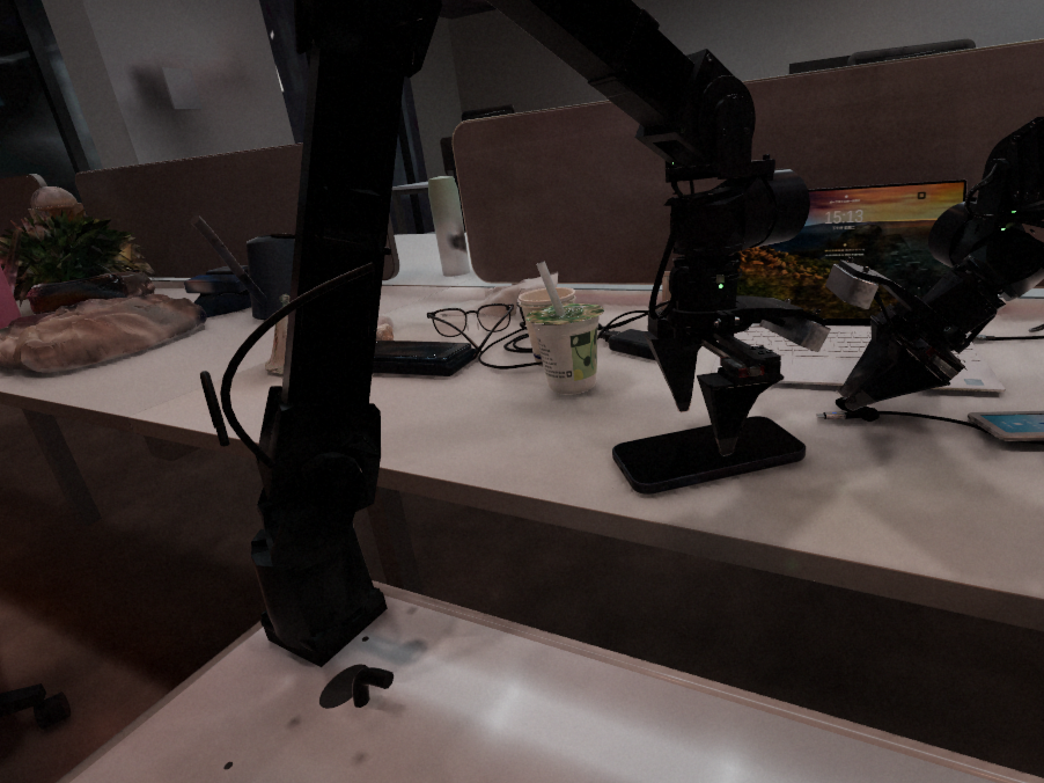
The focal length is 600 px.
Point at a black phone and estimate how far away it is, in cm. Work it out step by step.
Pixel: (661, 473)
Endpoints: (621, 471), (794, 436)
Span in the image = √((794 − 621)² + (471 − 436)²) = 177 px
Real span ≈ 16.8 cm
Depth = focal length × real span ÷ span in the image = 600 × 16.8 ÷ 177 = 56.9 cm
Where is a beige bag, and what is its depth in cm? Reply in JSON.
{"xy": [97, 320], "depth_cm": 103.1}
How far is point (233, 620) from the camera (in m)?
1.499
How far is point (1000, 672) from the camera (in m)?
1.158
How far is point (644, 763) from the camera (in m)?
0.284
